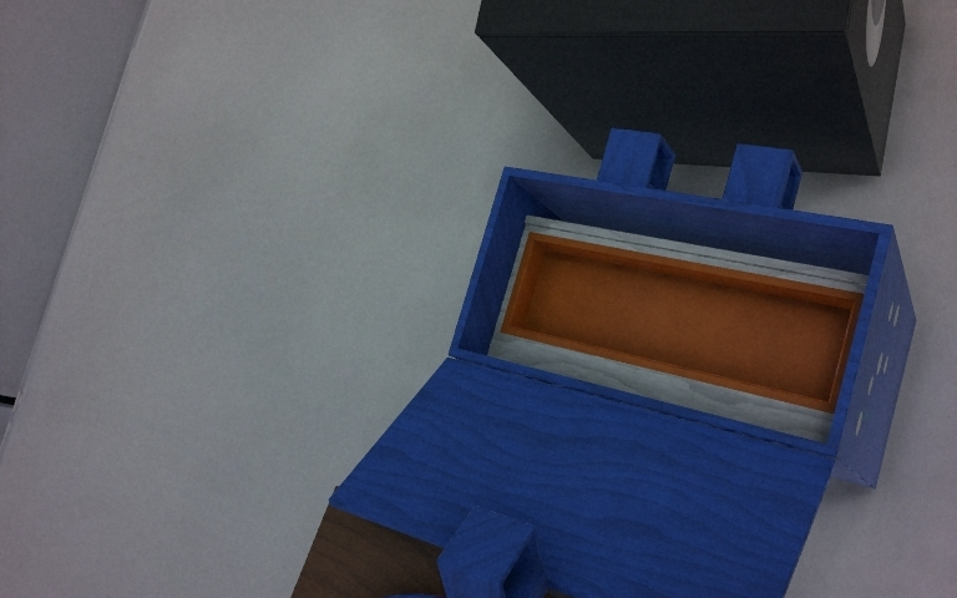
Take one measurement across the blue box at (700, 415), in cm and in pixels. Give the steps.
Real span ≈ 10.4 cm
Endpoints: (466, 292), (828, 483)
Apparent span = √((828 − 466)² + (483 − 292)²) = 409 px
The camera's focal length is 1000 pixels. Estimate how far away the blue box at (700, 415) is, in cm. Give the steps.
Distance from the camera = focal length × real span ÷ apparent span = 1000 × 10.4 ÷ 409 = 25.4 cm
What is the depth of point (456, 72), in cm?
41.0
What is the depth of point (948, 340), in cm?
30.5
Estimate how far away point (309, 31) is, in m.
0.451
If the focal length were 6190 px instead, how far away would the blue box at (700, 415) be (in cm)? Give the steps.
Distance from the camera = focal length × real span ÷ apparent span = 6190 × 10.4 ÷ 409 = 157.4 cm
